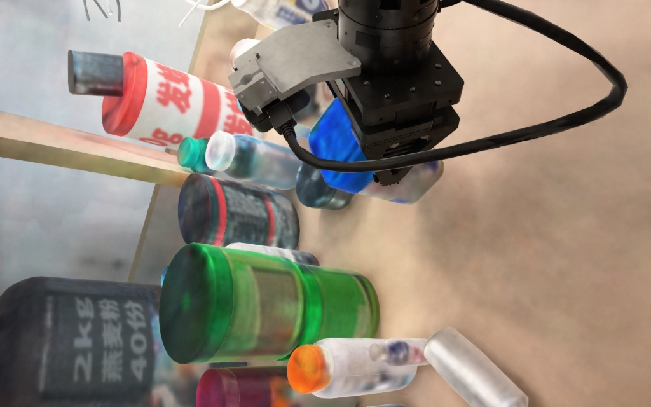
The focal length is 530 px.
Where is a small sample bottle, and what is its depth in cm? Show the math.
Position in the image: (415, 352)
Endpoints: (399, 338), (399, 366)
Size in pixels = 366 − 338 = 28 px
Actual size ≈ 2.1 cm
Depth = focal length × actual size ÷ size in pixels = 530 × 2.1 ÷ 28 = 39.8 cm
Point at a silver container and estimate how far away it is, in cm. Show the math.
Position in the image: (460, 360)
Endpoints: (457, 393), (490, 360)
Size in pixels = √((490 − 457)² + (393 − 360)²) = 47 px
Actual size ≈ 3.4 cm
Depth = focal length × actual size ÷ size in pixels = 530 × 3.4 ÷ 47 = 38.3 cm
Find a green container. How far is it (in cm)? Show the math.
Position in the image: (271, 304)
Endpoints: (253, 361), (264, 253)
Size in pixels = √((264 − 253)² + (361 − 253)²) = 109 px
Actual size ≈ 8.7 cm
Depth = focal length × actual size ÷ size in pixels = 530 × 8.7 ÷ 109 = 42.3 cm
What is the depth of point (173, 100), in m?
0.607
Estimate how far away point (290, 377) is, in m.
0.401
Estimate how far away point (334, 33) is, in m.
0.329
